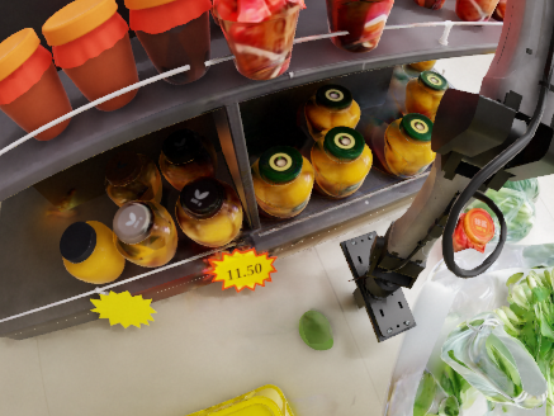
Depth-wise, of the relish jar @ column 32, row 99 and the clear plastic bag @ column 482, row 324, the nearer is the relish jar.
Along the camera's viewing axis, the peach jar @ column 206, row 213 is 20.3 inches out.
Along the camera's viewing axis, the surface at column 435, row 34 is 15.8 inches out.
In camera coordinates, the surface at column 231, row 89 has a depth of 13.1 inches.
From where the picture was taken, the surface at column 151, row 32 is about 10.1 inches away.
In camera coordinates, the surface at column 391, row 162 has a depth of 26.5 inches.
